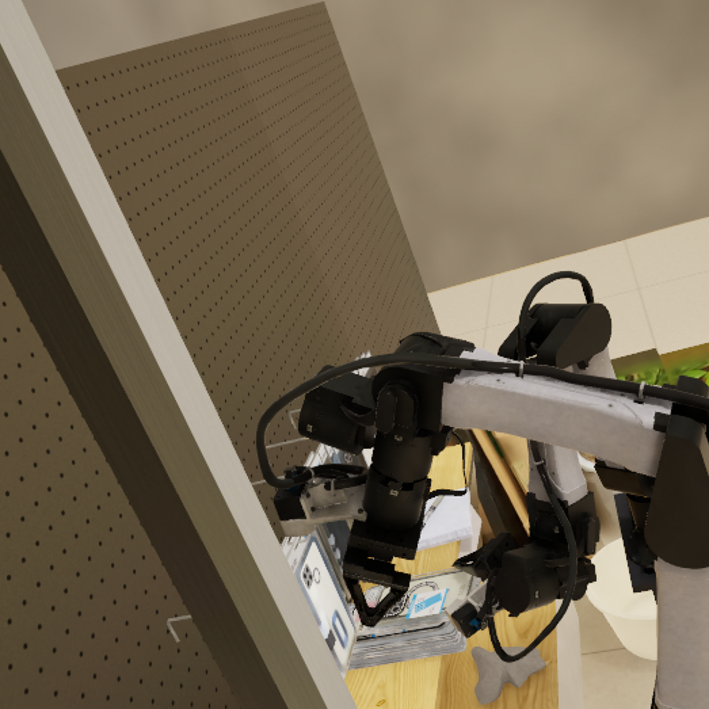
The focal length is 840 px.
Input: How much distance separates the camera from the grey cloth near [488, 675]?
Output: 146.5 centimetres
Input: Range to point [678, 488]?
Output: 64.0 centimetres
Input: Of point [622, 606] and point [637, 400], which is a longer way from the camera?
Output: point [622, 606]
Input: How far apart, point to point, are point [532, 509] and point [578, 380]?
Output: 45.4 centimetres
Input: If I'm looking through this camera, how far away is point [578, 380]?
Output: 68.1 centimetres
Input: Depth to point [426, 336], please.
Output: 74.6 centimetres
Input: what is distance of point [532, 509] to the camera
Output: 109.5 centimetres
